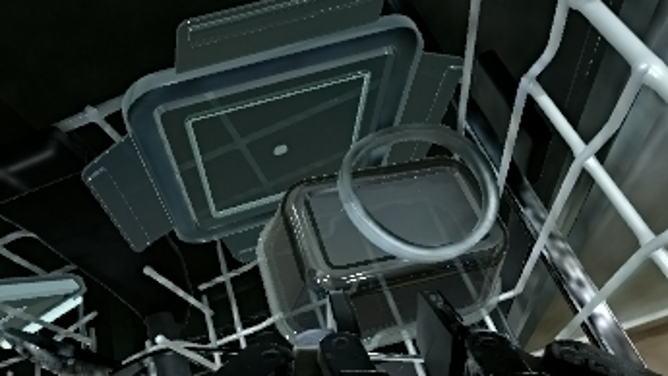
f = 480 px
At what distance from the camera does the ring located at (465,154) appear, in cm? 29.6 cm.
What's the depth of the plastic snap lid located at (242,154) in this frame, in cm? It's about 27.1 cm away.
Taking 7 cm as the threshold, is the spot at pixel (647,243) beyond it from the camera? Yes
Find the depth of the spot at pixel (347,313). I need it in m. It's roughly 0.143 m from the lens.
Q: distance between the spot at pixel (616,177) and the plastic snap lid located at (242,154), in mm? approx 216 mm
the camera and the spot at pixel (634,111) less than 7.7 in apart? No
